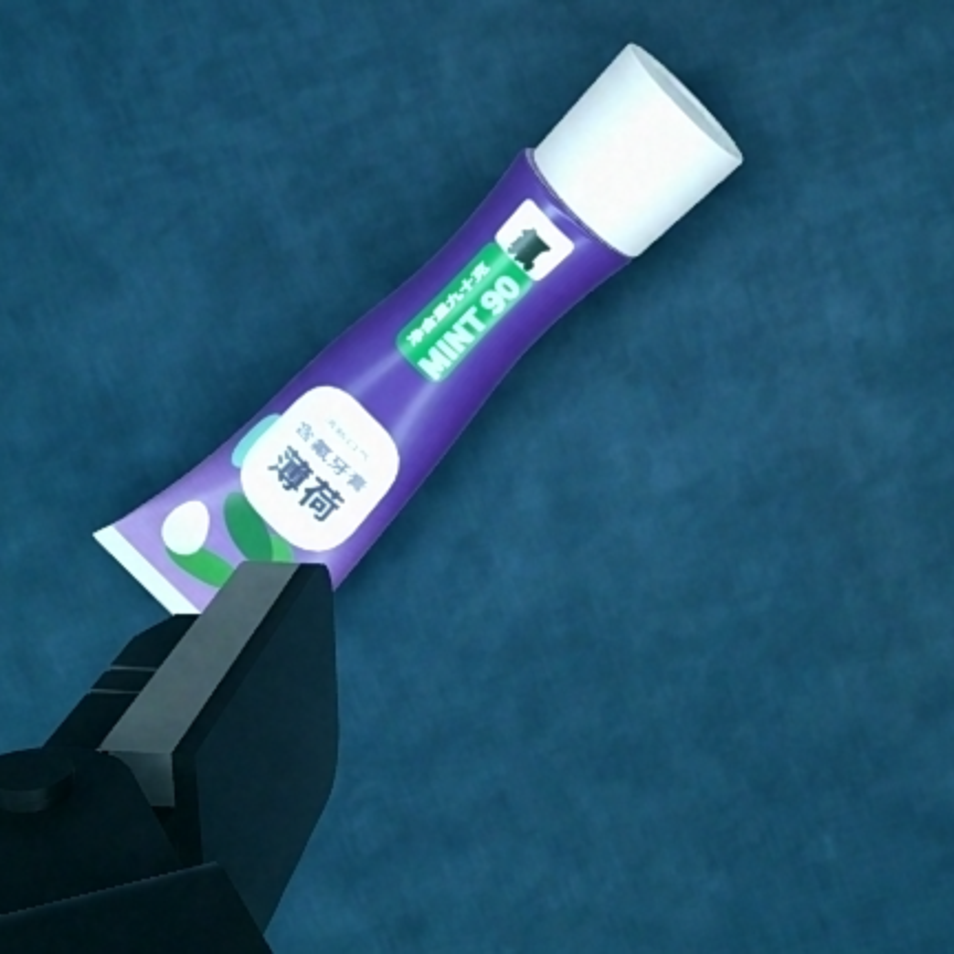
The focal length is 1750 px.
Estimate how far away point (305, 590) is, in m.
0.142
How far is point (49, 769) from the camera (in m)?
0.108
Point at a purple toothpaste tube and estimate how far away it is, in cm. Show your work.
Position in the image: (283, 460)
Endpoints: (322, 350), (430, 471)
Size in pixels = √((430 - 322)² + (471 - 350)²) = 162 px
Real size ≈ 3.5 cm
Distance = focal length · real size / size in pixels = 1750 · 3.5 / 162 = 37.8 cm
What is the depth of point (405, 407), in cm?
36.7
